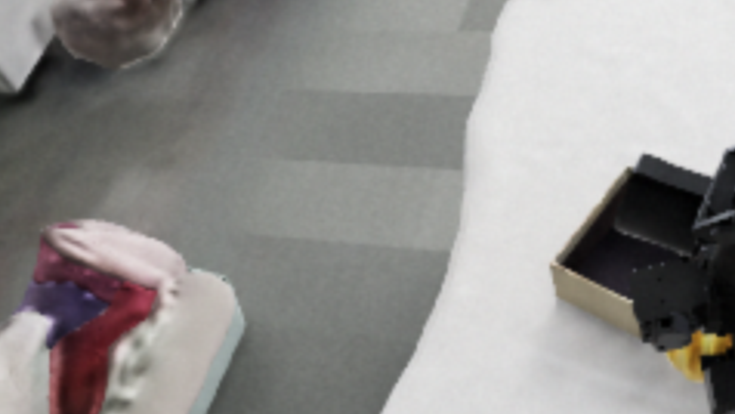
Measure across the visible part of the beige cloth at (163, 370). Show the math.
Physical size ≈ 21.7 cm
Edge pixels: (108, 346), (203, 388)
Size in the image = √((203 - 108)² + (388 - 346)²) = 104 px
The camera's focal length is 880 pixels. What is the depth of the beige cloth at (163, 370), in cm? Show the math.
Depth = focal length · physical size / size in the image = 880 · 21.7 / 104 = 183.6 cm
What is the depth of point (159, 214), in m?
2.307
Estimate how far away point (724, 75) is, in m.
1.124
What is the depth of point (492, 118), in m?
1.166
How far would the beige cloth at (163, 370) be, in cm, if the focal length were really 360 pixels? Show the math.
Depth = focal length · physical size / size in the image = 360 · 21.7 / 104 = 75.1 cm
